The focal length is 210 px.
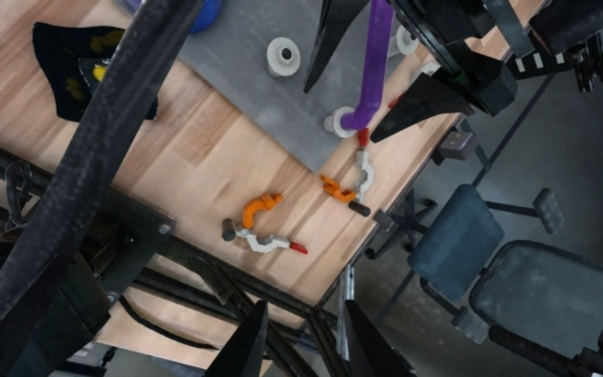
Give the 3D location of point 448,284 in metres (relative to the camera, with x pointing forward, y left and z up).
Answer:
(1.083, -0.746, -0.490)

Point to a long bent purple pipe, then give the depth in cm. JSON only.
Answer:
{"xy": [352, 118], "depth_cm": 25.5}

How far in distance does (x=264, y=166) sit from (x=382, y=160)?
22.2 centimetres

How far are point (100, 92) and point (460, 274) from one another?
144.4 centimetres

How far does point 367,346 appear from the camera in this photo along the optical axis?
0.07 m

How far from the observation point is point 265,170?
1.069ft

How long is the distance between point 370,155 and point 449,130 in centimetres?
19.7

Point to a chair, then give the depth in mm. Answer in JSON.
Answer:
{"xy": [522, 293], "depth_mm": 1009}

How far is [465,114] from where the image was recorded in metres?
0.17

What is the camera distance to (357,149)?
0.37m

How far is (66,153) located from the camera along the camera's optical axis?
2.3 cm

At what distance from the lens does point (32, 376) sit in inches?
4.87

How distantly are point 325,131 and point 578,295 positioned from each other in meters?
1.39

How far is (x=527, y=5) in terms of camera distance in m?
0.44

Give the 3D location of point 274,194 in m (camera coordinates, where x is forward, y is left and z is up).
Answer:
(0.335, 0.042, -0.010)

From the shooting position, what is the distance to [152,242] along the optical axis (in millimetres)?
269

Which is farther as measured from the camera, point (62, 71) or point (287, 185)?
point (287, 185)

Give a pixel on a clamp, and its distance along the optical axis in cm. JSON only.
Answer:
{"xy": [266, 245], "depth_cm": 33.0}

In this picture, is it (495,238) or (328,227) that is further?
(495,238)

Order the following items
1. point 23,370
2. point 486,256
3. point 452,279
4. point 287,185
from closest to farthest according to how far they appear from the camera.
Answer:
1. point 23,370
2. point 287,185
3. point 452,279
4. point 486,256
